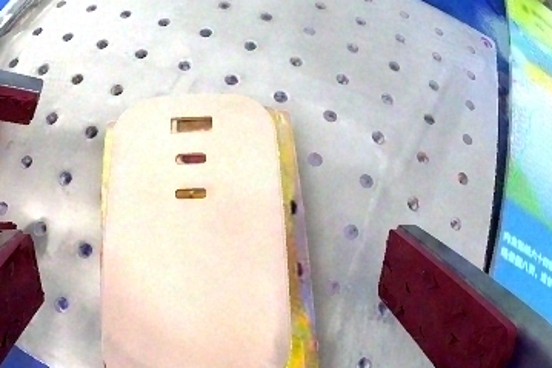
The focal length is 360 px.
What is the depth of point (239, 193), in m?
0.102
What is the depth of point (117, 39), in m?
0.164
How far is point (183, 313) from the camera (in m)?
0.093
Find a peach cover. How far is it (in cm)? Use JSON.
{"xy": [177, 316], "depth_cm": 9.3}
